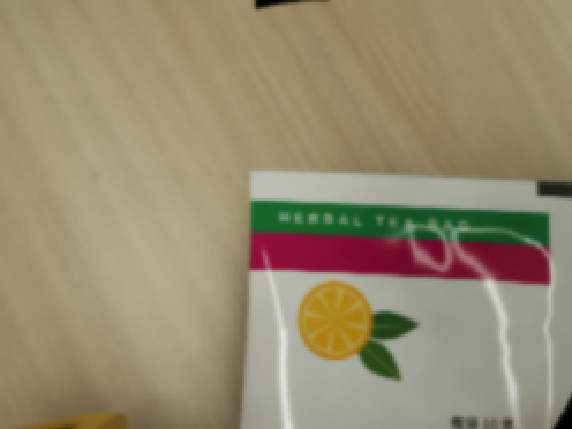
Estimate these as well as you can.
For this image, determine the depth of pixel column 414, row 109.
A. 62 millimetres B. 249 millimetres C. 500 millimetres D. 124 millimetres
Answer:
D
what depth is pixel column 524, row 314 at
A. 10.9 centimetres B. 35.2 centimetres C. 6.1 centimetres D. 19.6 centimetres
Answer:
A
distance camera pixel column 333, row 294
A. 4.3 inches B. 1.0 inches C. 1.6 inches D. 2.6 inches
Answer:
A
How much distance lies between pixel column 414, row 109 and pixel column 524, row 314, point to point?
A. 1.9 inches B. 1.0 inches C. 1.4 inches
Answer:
A
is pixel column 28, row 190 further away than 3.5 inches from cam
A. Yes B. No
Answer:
A
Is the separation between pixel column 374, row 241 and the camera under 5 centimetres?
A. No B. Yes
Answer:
A
